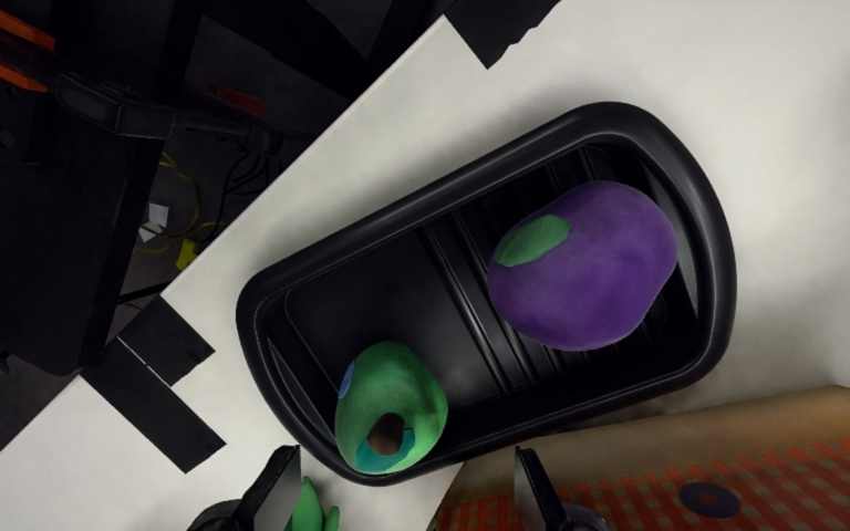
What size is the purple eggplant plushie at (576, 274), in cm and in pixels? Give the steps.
Real span ≈ 7.7 cm
Edge pixels: (519, 332), (651, 200)
Span in the image = sqrt((651 - 519)^2 + (332 - 200)^2) = 187 px
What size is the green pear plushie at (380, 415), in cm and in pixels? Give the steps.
Real span ≈ 6.0 cm
Edge pixels: (342, 455), (428, 368)
Span in the image = sqrt((428 - 342)^2 + (455 - 368)^2) = 122 px
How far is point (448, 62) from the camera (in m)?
0.18
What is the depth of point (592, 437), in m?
0.22
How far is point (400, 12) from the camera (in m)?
0.82
